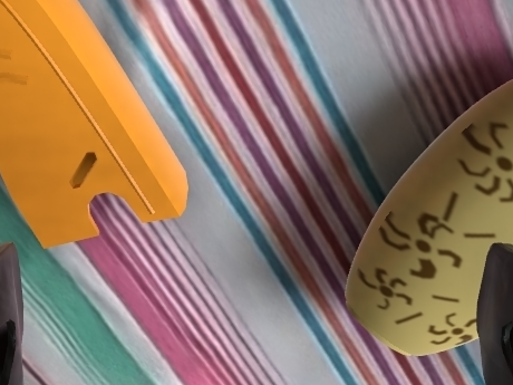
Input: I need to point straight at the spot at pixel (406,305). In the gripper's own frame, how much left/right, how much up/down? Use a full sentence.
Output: The alignment correction needed for the spot at pixel (406,305) in the gripper frame is 1.5 in right and 1.1 in down.
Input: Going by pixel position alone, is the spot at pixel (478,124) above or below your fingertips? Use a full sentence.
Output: The spot at pixel (478,124) appears above the fingertips in the image.
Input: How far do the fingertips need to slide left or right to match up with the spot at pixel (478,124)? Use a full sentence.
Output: The side offset from the fingertips to the spot at pixel (478,124) works out to 2.0 in right.
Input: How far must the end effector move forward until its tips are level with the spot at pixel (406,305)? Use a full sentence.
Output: The axial distance from the jaws to the spot at pixel (406,305) is 1.4 in.
